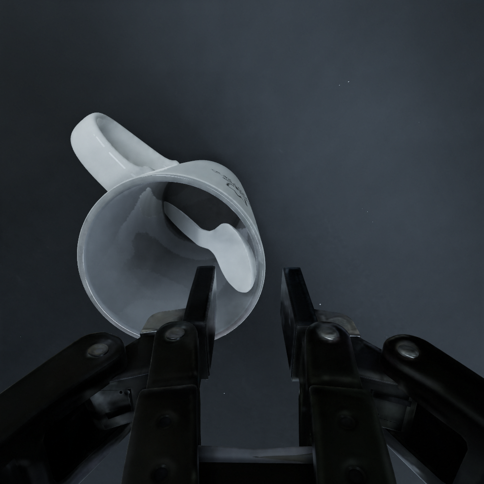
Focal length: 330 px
### Suppose you drive the end effector forward by 2 cm. Would you still come up short of the white plastic spoon at column 237, row 266?
yes

### In its own camera frame, must the tool tip rise or drop to point straight at the spot at pixel column 163, row 5?
up

### Sideways and up-down adjustment to point the claw at the spot at pixel column 108, row 128? Give it in cm. Round it.
7 cm left / 6 cm up

